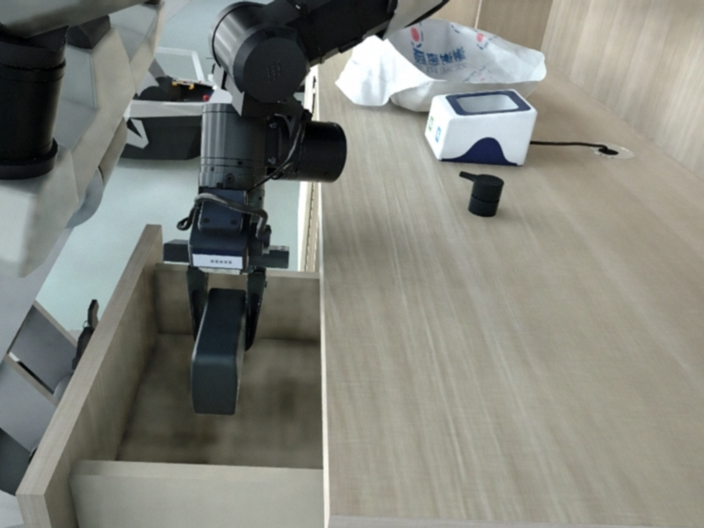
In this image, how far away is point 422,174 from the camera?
28.89 inches

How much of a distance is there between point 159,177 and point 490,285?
207.9 centimetres

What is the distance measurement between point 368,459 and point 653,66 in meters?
0.826

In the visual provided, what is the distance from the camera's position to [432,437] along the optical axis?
1.245 feet

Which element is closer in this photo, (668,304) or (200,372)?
(200,372)

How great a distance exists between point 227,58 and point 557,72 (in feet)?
3.151

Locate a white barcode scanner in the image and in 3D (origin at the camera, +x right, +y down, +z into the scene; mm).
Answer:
(505, 113), at (181, -178, 748)

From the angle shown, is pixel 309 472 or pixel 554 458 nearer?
pixel 554 458

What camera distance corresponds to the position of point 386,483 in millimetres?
346

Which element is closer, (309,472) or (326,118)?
(309,472)

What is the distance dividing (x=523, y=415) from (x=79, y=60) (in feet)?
1.863

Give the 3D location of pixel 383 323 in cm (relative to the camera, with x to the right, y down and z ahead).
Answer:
(2.4, 4.5, 47.3)

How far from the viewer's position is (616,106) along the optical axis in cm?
103.5

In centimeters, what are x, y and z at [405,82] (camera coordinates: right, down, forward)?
(7.5, -25.4, 87.8)

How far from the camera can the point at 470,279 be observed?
21.36 inches

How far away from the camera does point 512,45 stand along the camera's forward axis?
1025mm

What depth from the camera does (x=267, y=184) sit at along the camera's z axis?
8.015ft

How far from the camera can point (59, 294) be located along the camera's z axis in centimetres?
168.8
